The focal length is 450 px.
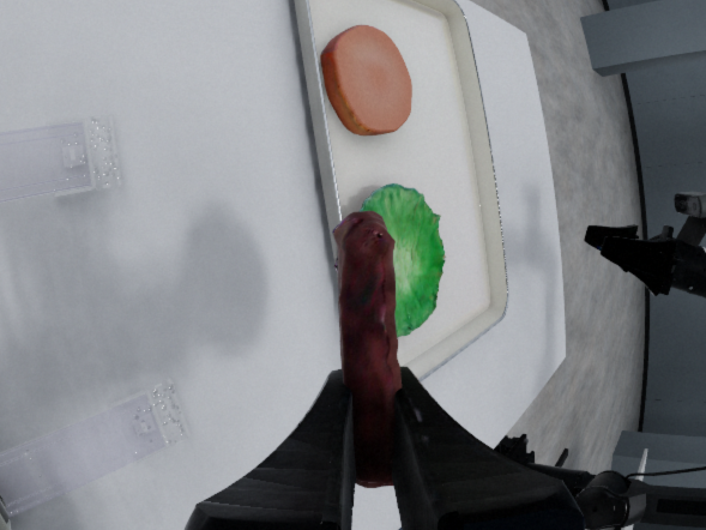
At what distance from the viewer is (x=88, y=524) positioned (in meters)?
0.19

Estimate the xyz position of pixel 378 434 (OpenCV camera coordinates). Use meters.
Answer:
(0.006, 0.040, 0.100)

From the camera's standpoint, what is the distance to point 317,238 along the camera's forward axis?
0.31 m

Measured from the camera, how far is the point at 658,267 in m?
0.39

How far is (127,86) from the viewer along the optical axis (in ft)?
0.69

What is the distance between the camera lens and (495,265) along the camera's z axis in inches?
19.23

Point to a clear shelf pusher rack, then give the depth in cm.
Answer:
(36, 157), 17.4 cm

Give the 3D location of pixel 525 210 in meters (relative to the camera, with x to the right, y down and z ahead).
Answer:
(0.247, -0.076, 0.602)

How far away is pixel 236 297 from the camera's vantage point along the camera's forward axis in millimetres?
266

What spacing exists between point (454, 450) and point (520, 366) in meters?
0.57

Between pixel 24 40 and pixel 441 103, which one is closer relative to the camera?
pixel 24 40

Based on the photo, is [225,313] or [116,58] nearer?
[116,58]

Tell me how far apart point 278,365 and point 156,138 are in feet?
0.53

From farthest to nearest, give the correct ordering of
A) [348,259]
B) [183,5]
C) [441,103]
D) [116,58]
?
[441,103]
[183,5]
[116,58]
[348,259]

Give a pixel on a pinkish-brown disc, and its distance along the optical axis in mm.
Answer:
(382, 77), 339 mm

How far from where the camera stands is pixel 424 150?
41.0 centimetres

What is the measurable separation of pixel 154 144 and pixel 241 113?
6.5 cm

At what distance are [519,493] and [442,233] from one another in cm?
38.8

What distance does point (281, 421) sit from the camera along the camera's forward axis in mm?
289
